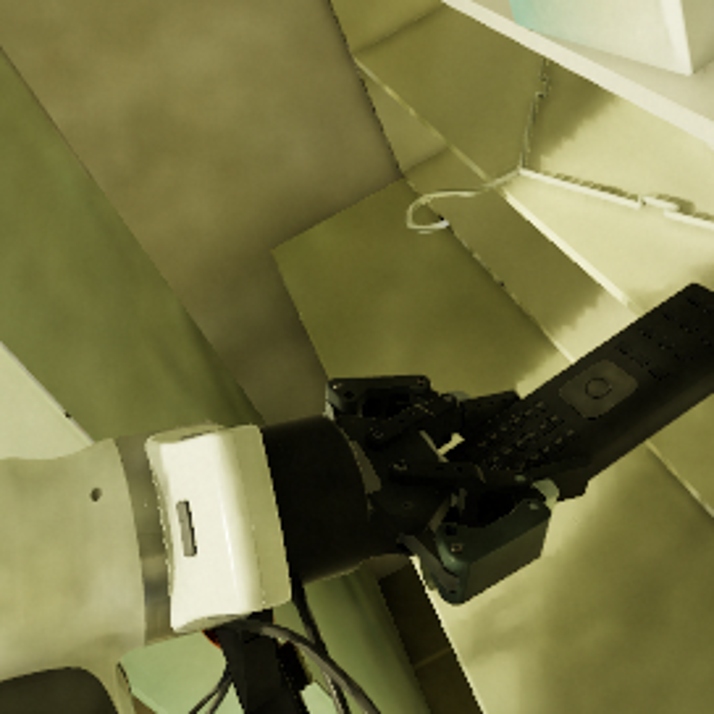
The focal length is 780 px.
**Question:** In this photo, does the black remote at (x=573, y=405) lie less than 0.7 m from the point the shot was taken from?
**Answer:** yes

**Question:** Depth of pixel (x=174, y=620) from the viewer, in meters? Leave out the unit.
**Answer:** 0.31

**Question:** From this vantage point, how far off is pixel (x=64, y=360), in meters? Leave out the unit.
**Answer:** 0.56

**Question:** Tell me the distance from the camera to pixel (x=439, y=439). Measure in meters. Leave out the unit.
**Answer:** 0.44

**Question:** Guess how far pixel (x=300, y=103) is from the lens. Measure in meters. Leave out the unit.
**Answer:** 0.97

**Question:** If I'm looking through this camera, how far away is pixel (x=195, y=337), in meters? Leave out the unit.
**Answer:** 1.07

**Question:** please estimate depth for pixel (x=93, y=458)
Measure in meters. Leave out the unit.
**Answer:** 0.32

**Question:** Please tell me the depth of pixel (x=465, y=468) as seen from the camera. Measure in meters. Leave out the unit.
**Answer:** 0.38

